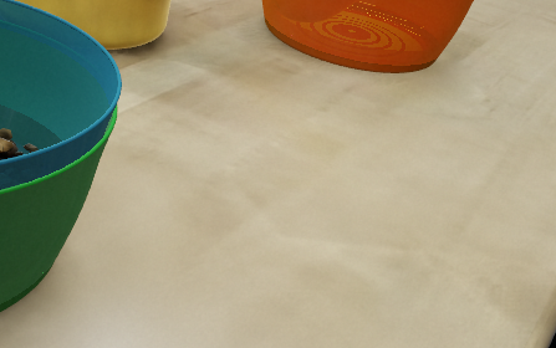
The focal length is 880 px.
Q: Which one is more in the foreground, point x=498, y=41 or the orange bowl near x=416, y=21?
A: orange bowl near x=416, y=21
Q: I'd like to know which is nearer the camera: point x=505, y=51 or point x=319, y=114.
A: point x=319, y=114
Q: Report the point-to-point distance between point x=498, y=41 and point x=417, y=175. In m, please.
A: 0.210
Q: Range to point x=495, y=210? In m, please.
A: 0.337
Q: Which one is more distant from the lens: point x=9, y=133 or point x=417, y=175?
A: point x=417, y=175
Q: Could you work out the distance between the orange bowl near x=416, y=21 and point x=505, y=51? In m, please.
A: 0.116
